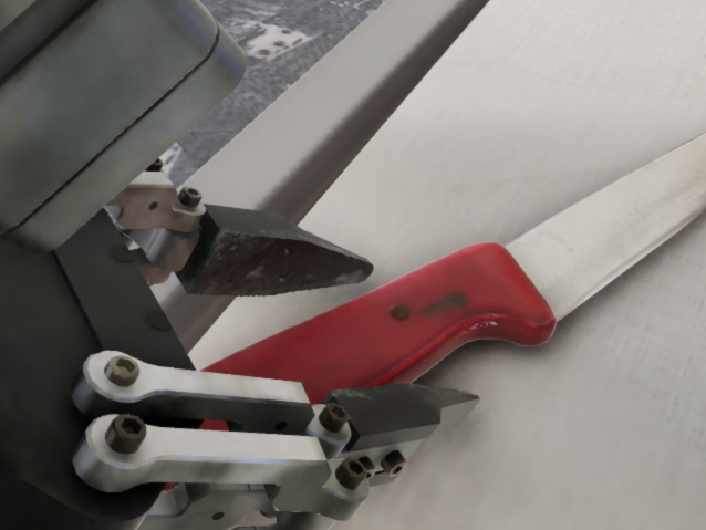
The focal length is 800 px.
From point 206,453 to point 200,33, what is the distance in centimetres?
6.2

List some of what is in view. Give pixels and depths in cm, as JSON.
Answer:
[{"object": "red handled knife", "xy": [487, 299], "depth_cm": 22.6}]

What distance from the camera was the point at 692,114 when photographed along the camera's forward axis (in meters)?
0.299

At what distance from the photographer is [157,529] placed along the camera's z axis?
0.502ft

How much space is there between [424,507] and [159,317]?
0.301 feet

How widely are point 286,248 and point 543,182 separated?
0.109 m

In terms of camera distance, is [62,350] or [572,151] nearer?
[62,350]

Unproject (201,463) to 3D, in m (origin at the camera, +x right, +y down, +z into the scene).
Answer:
(-0.022, 0.029, 0.123)

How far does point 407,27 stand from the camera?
35.6cm

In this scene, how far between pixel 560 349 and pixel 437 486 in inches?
2.22

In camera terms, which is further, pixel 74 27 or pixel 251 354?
pixel 251 354

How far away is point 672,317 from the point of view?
24.0 cm

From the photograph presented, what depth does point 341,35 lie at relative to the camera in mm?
512

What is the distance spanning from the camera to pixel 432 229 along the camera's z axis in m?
0.264

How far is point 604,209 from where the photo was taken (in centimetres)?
26.0

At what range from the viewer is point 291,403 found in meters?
0.144

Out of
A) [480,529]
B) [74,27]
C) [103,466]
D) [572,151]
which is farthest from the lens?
[572,151]

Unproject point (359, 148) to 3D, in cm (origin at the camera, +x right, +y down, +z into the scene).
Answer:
(0.3, -5.0, 33.9)
